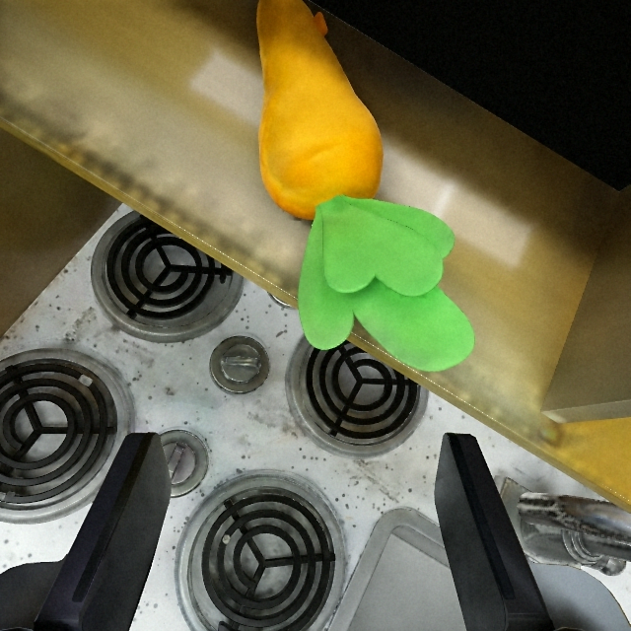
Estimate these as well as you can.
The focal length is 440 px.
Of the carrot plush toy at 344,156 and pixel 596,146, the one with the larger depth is pixel 596,146.
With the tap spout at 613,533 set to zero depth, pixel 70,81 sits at -5.5 cm.
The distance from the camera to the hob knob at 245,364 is 37.6 cm.
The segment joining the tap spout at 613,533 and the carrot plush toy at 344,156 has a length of 23.5 cm.
